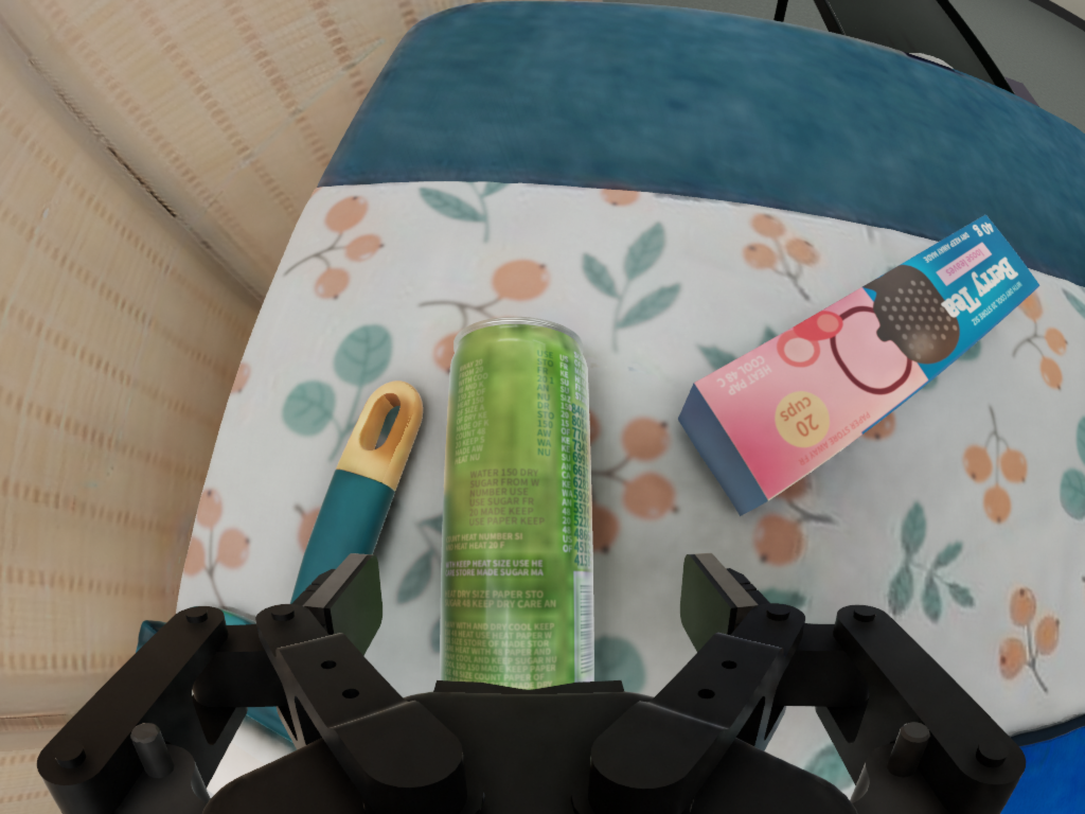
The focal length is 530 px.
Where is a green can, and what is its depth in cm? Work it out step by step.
Pixel: (543, 420)
Endpoints: (442, 503), (592, 503)
Span in pixels = 592 − 442 = 150 px
Physical span ≈ 5.4 cm
Depth = focal length × physical span ÷ span in pixels = 530 × 5.4 ÷ 150 = 19.1 cm
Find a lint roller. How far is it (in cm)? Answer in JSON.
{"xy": [332, 536], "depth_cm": 20.4}
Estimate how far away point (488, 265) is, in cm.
27.1
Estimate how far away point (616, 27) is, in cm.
34.5
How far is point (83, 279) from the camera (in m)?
0.330
